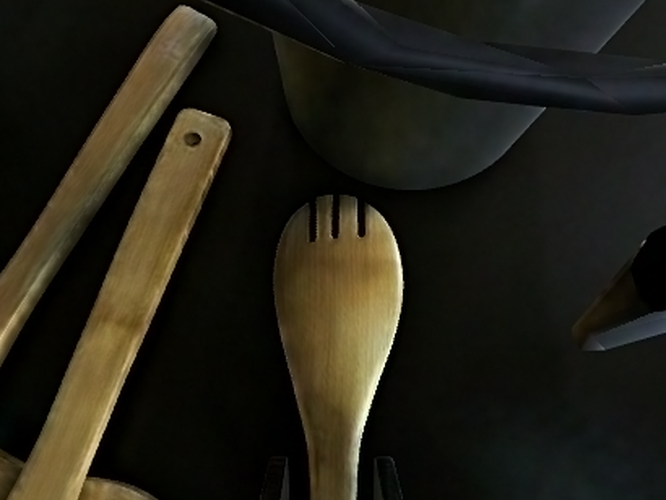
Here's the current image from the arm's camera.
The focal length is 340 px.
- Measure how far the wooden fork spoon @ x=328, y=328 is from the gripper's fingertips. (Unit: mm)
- 58 millimetres
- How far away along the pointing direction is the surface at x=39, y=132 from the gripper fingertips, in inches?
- 2.8 inches
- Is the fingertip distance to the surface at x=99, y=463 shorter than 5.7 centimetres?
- no
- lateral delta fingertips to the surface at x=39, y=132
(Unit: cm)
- 14.9 centimetres left
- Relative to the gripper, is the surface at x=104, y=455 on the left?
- yes
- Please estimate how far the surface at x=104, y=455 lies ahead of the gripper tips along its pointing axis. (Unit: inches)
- 0.5 inches
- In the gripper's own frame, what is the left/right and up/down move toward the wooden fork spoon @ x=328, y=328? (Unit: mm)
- 1 millimetre left, 54 millimetres up
